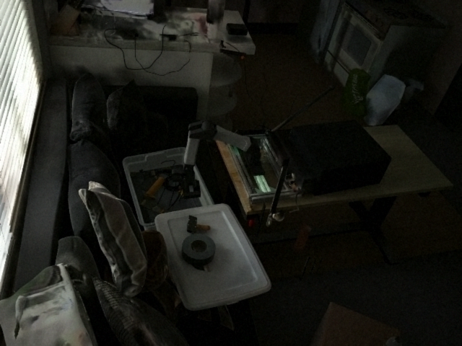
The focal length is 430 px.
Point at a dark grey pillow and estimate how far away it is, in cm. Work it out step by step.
Pixel: (146, 329)
Opposite edges: (119, 341), (145, 302)
Size in the image = sqrt((145 - 119)^2 + (341 - 302)^2) = 47 px
Real size ≈ 17.4 cm
Depth = focal length * real size / size in the image = 430 * 17.4 / 47 = 159.2 cm
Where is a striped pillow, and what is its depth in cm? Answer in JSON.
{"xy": [128, 280], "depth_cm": 161.6}
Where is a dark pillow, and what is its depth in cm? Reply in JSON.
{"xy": [123, 125], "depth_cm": 240.9}
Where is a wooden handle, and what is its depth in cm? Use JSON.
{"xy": [149, 194], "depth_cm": 243.9}
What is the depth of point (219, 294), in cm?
185.1
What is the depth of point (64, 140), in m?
2.222
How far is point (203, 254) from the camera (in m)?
1.955
